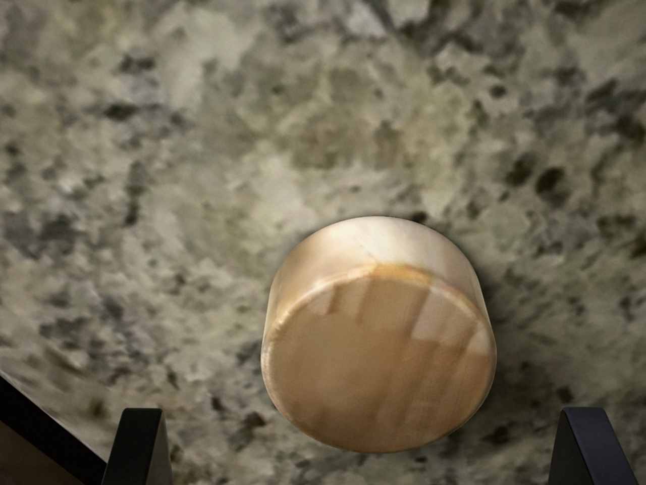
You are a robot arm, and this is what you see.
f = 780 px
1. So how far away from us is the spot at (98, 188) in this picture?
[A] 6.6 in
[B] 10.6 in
A
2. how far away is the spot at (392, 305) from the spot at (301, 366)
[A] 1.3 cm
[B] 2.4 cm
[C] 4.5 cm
B
